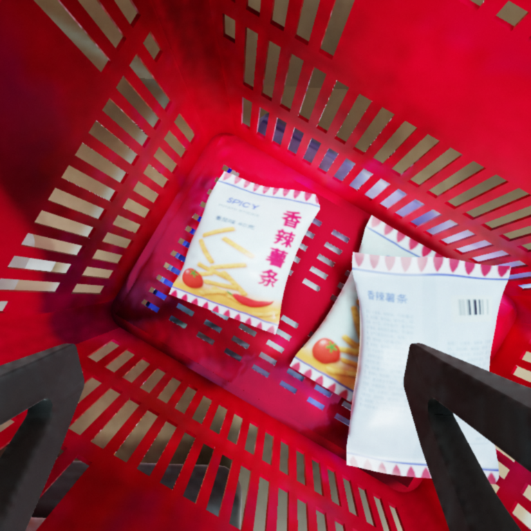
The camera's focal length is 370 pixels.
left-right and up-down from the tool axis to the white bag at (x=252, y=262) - left 0.4 centimetres / down 3.6 centimetres
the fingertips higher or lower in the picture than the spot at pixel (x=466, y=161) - lower
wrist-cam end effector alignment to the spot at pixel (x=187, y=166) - left 5.5 centimetres / up 2.2 centimetres
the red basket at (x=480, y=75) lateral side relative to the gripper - right
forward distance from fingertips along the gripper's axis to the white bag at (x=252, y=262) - 15.8 centimetres
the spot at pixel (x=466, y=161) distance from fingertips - 15.7 centimetres
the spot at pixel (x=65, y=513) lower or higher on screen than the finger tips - lower
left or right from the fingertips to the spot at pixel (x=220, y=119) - left
